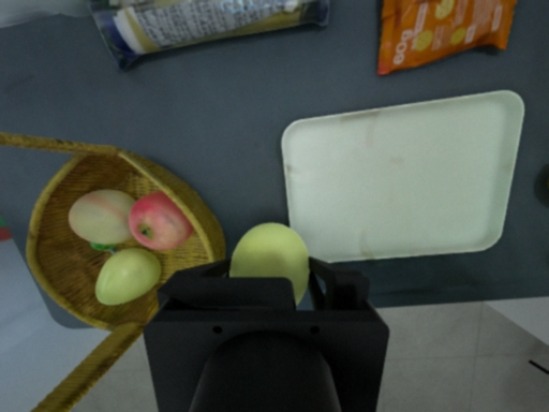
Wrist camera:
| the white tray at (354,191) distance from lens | 27cm. |
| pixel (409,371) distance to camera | 125cm. |
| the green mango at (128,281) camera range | 26cm. |
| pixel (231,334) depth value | 7cm. |
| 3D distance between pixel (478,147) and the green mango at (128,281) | 54cm. |
